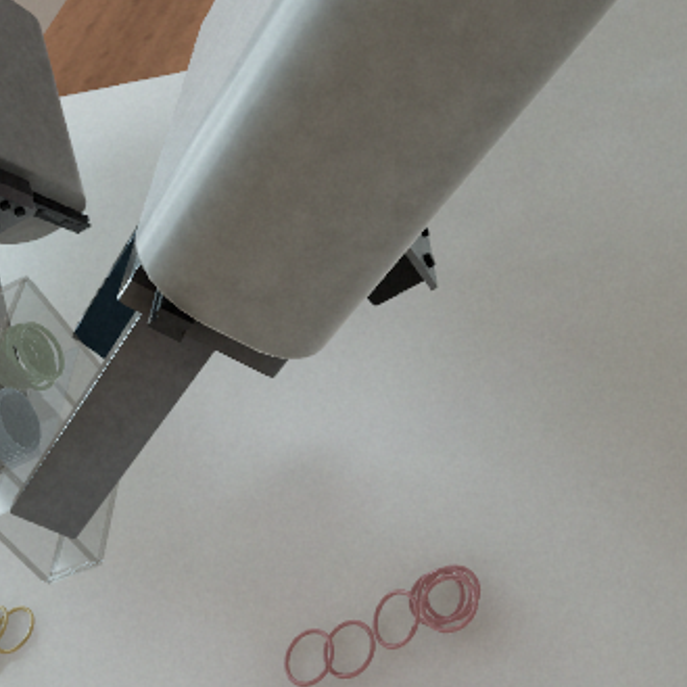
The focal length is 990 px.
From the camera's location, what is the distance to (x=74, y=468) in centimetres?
25.1

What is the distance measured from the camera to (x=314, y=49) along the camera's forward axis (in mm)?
155

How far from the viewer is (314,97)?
15.7 centimetres

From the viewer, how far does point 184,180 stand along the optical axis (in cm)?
17.6

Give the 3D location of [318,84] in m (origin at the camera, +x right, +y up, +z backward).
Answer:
(-0.004, 0.042, -0.156)

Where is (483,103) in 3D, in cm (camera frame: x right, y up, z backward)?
(2.3, 3.9, -15.8)

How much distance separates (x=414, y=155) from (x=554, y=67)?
2.7 centimetres

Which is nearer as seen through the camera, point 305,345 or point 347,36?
point 347,36

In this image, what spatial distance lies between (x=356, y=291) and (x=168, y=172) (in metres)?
0.043

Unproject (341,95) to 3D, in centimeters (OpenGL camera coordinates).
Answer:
(0.0, 4.0, -15.6)

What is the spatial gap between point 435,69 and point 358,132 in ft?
0.053

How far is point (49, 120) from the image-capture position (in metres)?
0.381

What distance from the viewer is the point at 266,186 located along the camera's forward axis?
166 millimetres

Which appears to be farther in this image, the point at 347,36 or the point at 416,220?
the point at 416,220

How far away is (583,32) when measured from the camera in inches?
6.17

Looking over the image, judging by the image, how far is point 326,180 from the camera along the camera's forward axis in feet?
0.542

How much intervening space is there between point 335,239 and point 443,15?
0.043 meters

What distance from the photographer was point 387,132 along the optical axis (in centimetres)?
16.0
